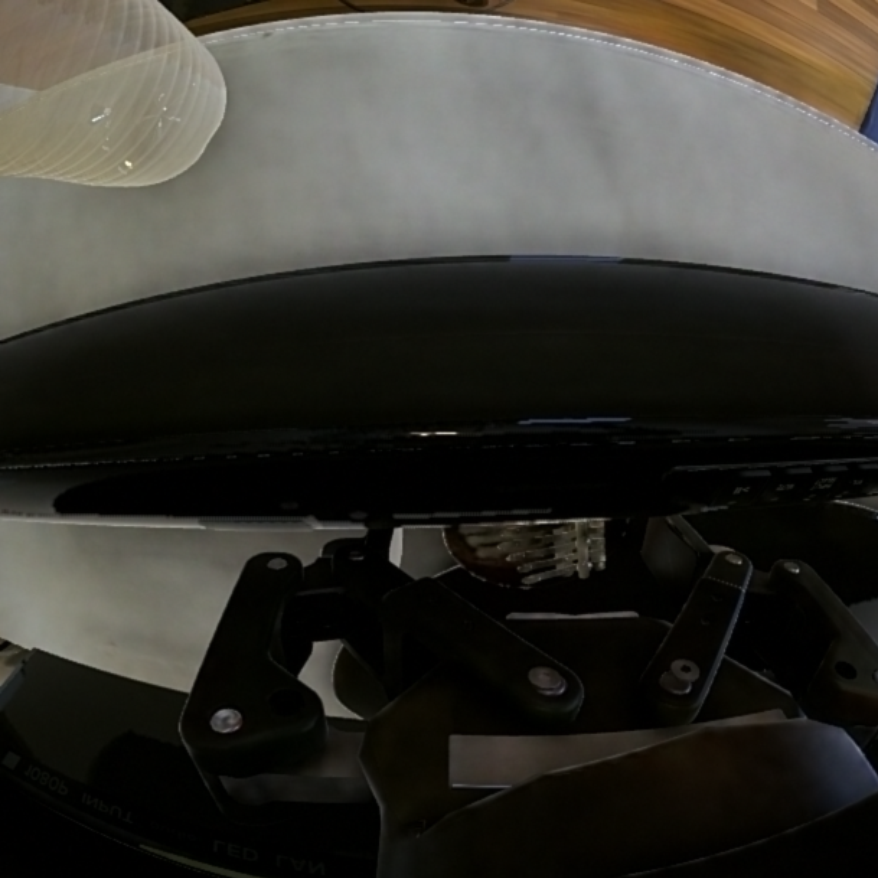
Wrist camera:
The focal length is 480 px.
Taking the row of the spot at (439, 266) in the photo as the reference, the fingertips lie below it.
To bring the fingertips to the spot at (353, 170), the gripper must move 6 cm to the left, 12 cm up and 1 cm forward.
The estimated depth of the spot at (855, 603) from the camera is 21 cm.
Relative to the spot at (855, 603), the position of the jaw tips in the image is higher.
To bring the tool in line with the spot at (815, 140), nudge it right.
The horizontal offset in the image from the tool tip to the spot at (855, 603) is 22 cm to the right.
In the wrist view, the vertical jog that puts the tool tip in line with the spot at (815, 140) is 16 cm up.
